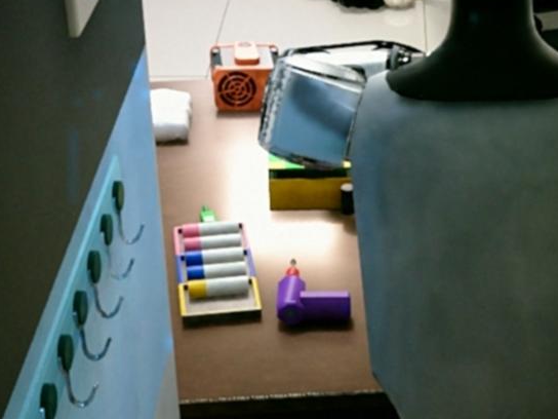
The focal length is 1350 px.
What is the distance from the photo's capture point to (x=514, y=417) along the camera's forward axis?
3.300 ft

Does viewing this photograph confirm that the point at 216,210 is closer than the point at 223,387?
No

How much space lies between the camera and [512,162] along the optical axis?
941 millimetres

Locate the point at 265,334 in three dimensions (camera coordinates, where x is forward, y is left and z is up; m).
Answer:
(1.328, 0.014, -0.123)

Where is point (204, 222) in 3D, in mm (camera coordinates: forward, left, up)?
(1507, 83, -14)

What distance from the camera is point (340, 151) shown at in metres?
0.995

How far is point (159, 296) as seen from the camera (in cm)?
108.8

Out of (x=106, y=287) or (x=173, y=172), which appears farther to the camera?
(x=173, y=172)

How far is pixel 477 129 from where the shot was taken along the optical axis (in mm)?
941

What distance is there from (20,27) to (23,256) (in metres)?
0.113

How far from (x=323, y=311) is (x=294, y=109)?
367 millimetres

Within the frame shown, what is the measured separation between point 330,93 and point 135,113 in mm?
145

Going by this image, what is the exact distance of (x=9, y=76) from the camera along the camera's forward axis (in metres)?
0.645

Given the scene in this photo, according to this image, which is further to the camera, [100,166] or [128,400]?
[128,400]

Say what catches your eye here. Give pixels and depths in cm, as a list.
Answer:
- drill [316,308]: 133.1 cm
- white yellow cylinder [223,283]: 137.5 cm

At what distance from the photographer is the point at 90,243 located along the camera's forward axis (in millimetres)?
817

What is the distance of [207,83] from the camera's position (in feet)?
6.083

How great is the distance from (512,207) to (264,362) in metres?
0.410
